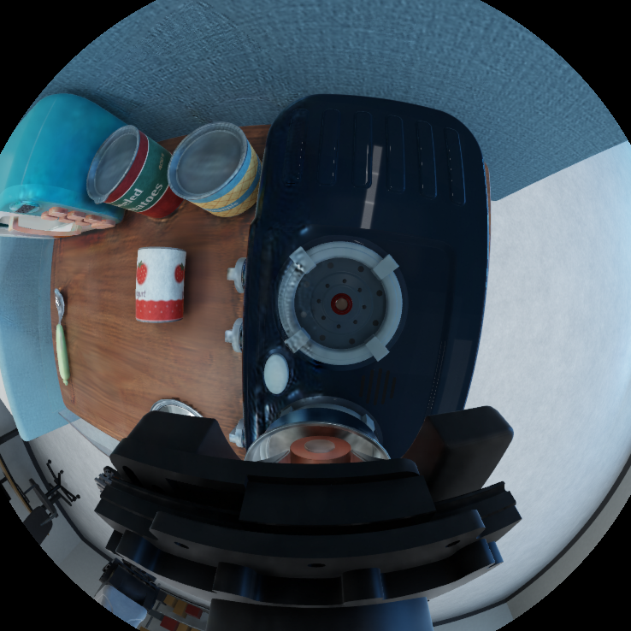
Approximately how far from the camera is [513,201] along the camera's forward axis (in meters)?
0.769

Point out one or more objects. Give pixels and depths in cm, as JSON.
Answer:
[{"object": "tomato can", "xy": [135, 174], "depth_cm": 12.8}, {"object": "tin can", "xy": [230, 170], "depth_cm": 14.5}, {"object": "white stove button", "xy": [278, 380], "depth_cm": 16.5}]

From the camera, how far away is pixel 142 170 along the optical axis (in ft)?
0.431

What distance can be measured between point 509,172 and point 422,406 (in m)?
0.279

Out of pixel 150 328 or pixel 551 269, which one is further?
pixel 551 269

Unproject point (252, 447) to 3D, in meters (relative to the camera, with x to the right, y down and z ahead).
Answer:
(-0.038, 0.080, 0.132)

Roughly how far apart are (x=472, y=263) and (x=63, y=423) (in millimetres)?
760

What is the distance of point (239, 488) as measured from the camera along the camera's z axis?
3.1 centimetres

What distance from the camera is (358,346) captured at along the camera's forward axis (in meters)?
0.158

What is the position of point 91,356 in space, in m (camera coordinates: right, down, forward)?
(-0.304, 0.054, 0.234)

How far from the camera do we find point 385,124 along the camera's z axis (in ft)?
0.456

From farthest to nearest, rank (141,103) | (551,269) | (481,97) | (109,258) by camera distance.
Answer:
(551,269), (109,258), (141,103), (481,97)

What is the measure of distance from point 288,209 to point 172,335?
16.6cm

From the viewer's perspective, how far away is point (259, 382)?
0.169m

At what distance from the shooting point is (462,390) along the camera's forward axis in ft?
0.517

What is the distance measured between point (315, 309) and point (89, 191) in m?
0.211

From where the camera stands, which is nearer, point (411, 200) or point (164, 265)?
point (411, 200)

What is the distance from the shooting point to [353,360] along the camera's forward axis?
156 millimetres
